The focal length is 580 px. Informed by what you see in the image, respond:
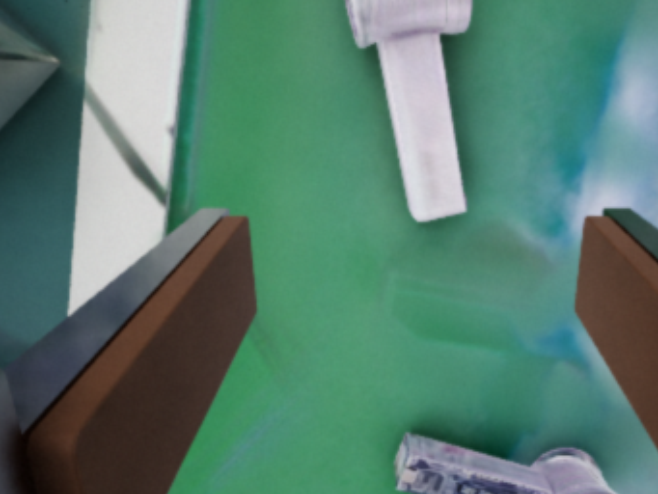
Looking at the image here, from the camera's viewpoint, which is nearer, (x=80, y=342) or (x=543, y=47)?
(x=80, y=342)

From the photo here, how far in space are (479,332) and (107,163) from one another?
23.1cm

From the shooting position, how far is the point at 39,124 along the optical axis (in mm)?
307

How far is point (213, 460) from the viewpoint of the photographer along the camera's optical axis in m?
0.373

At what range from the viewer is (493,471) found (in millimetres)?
353

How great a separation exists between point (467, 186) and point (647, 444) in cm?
23.4

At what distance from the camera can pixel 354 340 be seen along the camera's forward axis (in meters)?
0.356

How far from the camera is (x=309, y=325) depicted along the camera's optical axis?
35.2 centimetres

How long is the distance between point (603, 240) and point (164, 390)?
0.053 meters

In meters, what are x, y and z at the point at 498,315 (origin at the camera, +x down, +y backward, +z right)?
(0.043, -0.356, 0.108)

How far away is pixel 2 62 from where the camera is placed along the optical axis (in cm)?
24.1

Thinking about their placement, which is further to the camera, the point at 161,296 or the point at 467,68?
the point at 467,68

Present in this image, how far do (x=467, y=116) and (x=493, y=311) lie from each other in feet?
0.399

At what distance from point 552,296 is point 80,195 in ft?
0.899

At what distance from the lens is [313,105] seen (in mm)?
316

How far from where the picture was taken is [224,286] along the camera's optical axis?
0.072 meters

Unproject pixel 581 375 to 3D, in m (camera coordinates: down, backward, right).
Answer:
(0.086, -0.371, 0.169)

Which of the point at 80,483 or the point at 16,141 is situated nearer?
the point at 80,483

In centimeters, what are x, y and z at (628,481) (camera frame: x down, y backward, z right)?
(16.8, -39.7, 21.5)

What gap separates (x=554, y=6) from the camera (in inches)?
12.04

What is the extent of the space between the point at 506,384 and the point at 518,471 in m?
0.054
